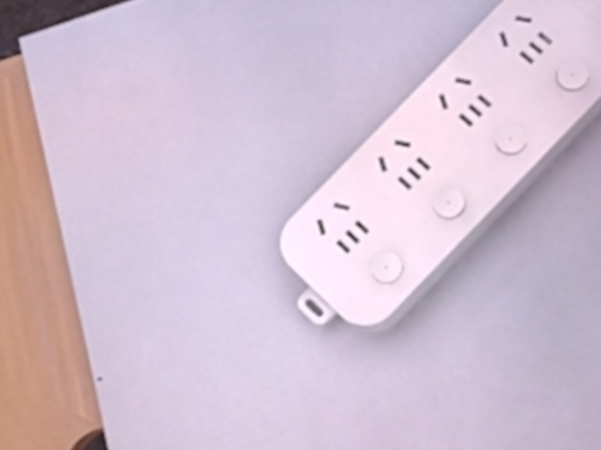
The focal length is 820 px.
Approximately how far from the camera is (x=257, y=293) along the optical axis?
422 mm

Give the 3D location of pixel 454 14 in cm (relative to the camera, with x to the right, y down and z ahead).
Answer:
(8.2, -11.1, 43.4)

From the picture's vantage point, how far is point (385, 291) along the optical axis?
37.7 centimetres

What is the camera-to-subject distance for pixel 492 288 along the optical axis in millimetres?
397

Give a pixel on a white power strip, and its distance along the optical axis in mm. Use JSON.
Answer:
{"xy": [508, 66], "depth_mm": 389}

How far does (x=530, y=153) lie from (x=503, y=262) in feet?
0.186

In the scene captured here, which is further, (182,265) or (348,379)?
(182,265)

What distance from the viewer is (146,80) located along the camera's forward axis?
18.24 inches

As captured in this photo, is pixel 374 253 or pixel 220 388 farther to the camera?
pixel 220 388

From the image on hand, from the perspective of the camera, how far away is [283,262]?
16.65 inches

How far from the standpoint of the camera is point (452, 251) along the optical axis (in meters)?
0.379

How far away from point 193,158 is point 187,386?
0.121m

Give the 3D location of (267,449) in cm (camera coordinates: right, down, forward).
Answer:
(-1.6, 11.2, 40.2)

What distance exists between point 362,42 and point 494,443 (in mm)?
220

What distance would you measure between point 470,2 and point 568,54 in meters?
0.072

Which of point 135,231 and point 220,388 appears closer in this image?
point 220,388

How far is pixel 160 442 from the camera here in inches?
16.33

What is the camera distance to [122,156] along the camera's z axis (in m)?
0.456
